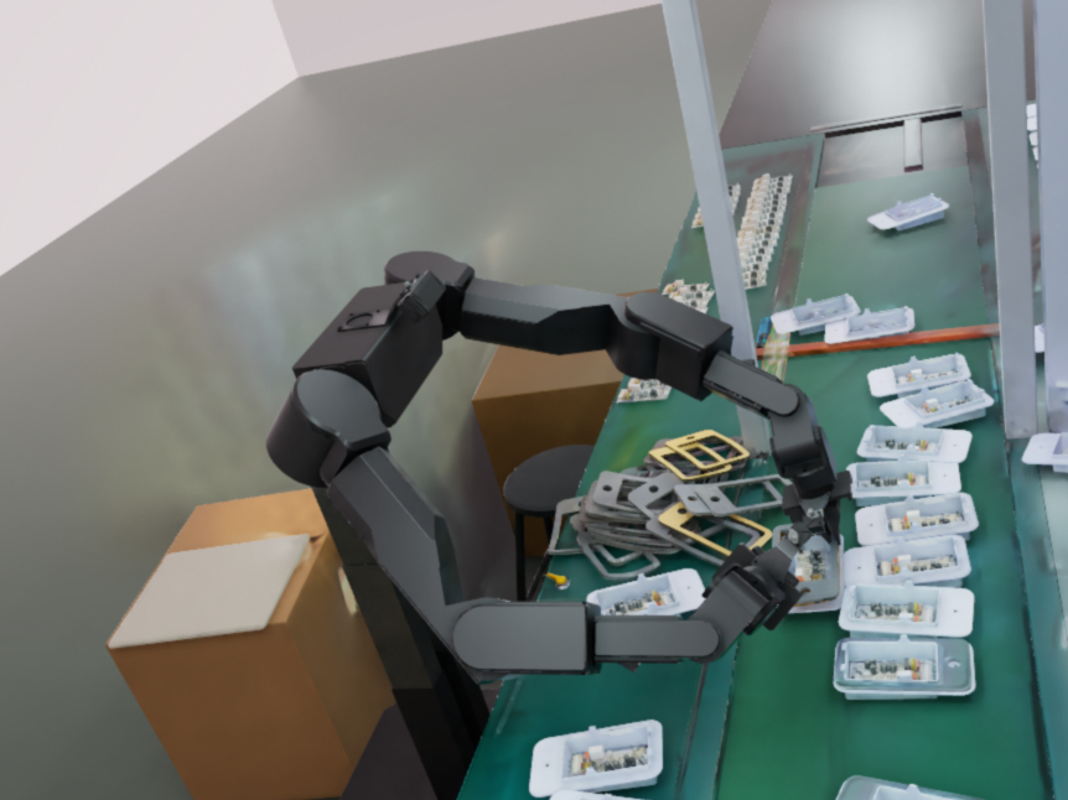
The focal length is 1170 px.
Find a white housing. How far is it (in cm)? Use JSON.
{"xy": [921, 565], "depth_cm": 172.4}
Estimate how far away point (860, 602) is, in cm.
169.3
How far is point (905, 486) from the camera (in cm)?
186.1
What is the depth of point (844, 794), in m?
1.38
